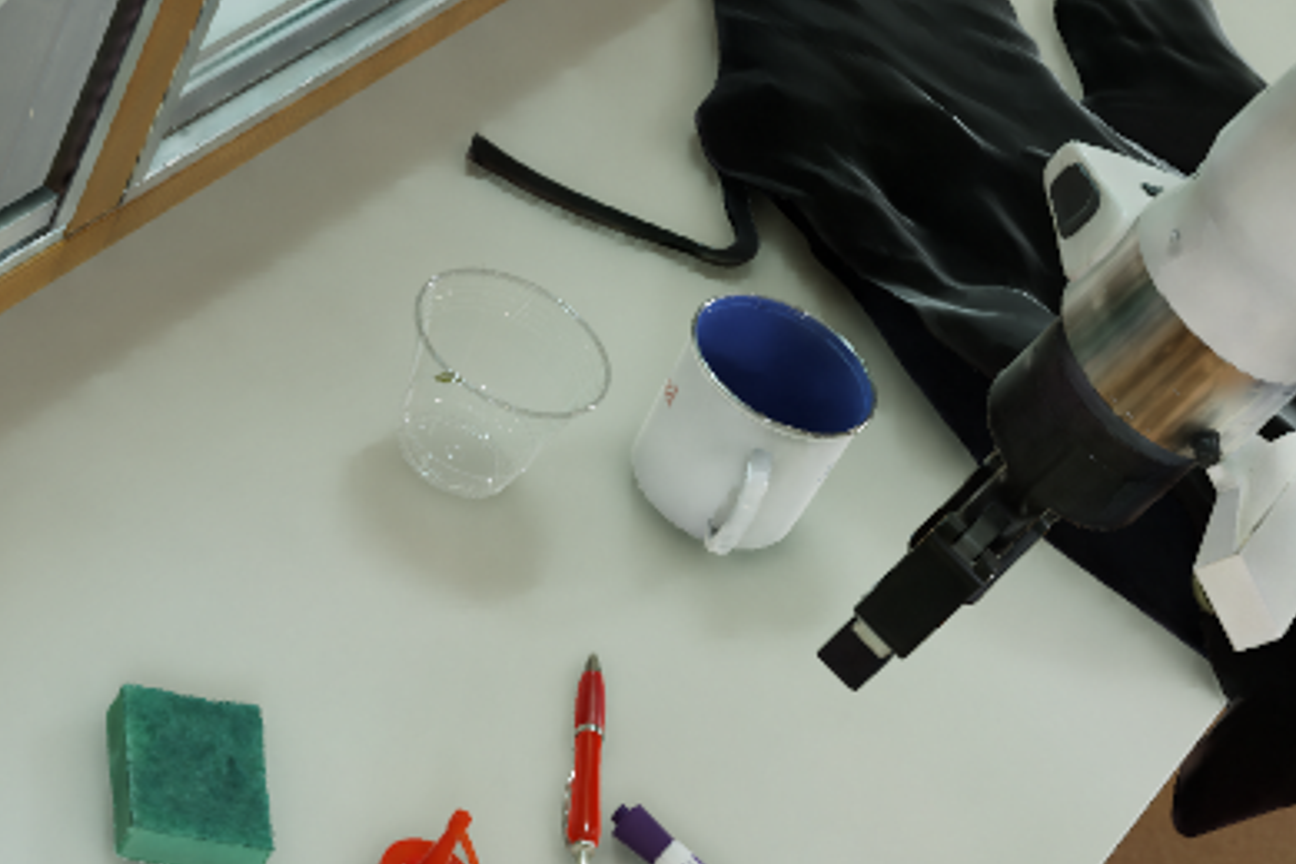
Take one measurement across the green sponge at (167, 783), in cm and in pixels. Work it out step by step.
Real span ≈ 6.2 cm
Opposite edges: (113, 787), (265, 777)
Apparent span = sqrt((265 - 113)^2 + (787 - 777)^2) = 152 px
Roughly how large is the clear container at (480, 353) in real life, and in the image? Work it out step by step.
Real span ≈ 10.4 cm
Opposite edges: (402, 453), (558, 297)
Apparent span = sqrt((558 - 402)^2 + (453 - 297)^2) = 221 px
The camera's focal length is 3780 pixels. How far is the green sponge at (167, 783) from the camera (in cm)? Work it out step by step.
Depth = focal length * real span / apparent span = 3780 * 6.2 / 152 = 154.2 cm
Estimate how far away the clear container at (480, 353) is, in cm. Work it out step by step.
Depth = focal length * real span / apparent span = 3780 * 10.4 / 221 = 177.9 cm
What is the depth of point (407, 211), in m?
1.900
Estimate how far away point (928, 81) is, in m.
2.152
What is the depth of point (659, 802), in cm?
170.0
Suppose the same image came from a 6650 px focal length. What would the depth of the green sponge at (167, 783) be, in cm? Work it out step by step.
Depth = focal length * real span / apparent span = 6650 * 6.2 / 152 = 271.2 cm
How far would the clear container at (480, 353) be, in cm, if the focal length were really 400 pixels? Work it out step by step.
Depth = focal length * real span / apparent span = 400 * 10.4 / 221 = 18.8 cm
